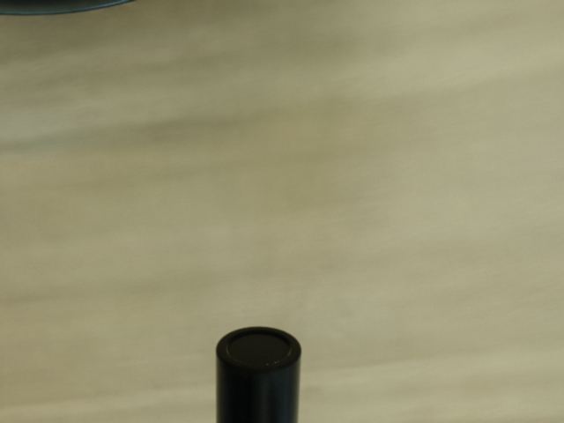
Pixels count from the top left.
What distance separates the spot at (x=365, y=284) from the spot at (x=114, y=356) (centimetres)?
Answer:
My estimate is 10.5 centimeters.
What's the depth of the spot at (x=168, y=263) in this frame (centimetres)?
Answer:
It's 19.7 centimeters away.
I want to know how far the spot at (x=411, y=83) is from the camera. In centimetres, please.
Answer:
The spot at (x=411, y=83) sits about 17.2 centimeters away.
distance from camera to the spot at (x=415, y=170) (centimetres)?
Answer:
Roughly 18.2 centimeters from the viewpoint.
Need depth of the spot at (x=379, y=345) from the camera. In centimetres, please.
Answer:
It's about 20.5 centimeters away.
